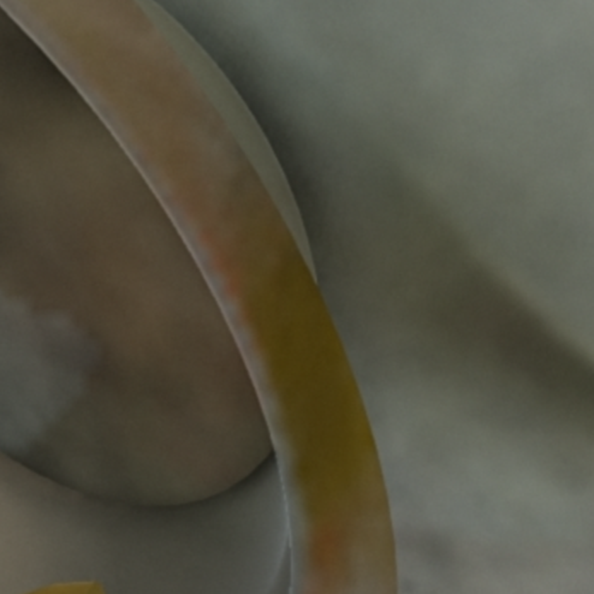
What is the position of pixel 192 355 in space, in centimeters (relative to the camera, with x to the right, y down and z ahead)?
(-1.4, 0.8, 13.2)

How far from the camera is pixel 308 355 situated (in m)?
0.073

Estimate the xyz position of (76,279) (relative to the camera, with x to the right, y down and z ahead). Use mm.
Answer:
(-31, -3, 136)

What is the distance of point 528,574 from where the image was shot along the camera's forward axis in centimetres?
13.1

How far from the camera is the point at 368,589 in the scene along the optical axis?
0.083 meters

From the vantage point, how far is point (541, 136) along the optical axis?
9.9cm

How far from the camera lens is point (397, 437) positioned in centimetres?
13.0

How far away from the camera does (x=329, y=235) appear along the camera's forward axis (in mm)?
118

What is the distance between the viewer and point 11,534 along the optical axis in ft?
0.529

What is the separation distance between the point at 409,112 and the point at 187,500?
7.5cm

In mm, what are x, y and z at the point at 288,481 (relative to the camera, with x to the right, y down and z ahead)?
(-1, 16, 82)

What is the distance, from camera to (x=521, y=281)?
0.357 ft

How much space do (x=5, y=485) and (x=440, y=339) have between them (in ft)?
0.286

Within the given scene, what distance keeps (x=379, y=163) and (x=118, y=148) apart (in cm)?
3.4

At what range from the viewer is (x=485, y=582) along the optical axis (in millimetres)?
136
